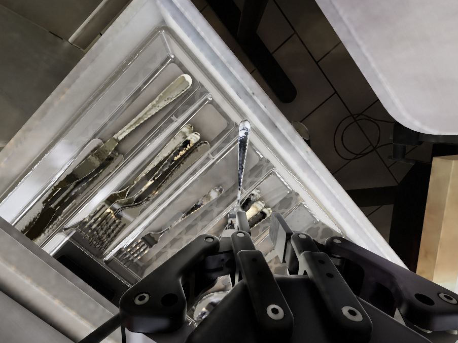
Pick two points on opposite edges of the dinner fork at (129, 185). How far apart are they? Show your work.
Actual size ≈ 19.8 cm
Endpoints: (83, 228), (193, 127)
Size in the image = √((193 - 83)² + (228 - 127)²) = 149 px
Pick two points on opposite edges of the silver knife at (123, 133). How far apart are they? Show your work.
Actual size ≈ 21.8 cm
Endpoints: (63, 187), (190, 76)
Size in the image = √((190 - 63)² + (187 - 76)²) = 169 px
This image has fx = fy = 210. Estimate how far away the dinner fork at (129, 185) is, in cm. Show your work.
Distance = focal length × actual size / size in the image = 210 × 19.8 / 149 = 27.9 cm
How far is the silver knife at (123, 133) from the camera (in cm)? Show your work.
Distance = focal length × actual size / size in the image = 210 × 21.8 / 169 = 27.1 cm
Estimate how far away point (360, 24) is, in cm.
22.4
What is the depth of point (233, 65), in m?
0.18
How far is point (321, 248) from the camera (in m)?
0.12
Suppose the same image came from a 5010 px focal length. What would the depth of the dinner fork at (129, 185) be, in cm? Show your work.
Distance = focal length × actual size / size in the image = 5010 × 19.8 / 149 = 665.8 cm
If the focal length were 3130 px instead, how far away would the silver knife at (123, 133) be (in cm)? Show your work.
Distance = focal length × actual size / size in the image = 3130 × 21.8 / 169 = 403.8 cm
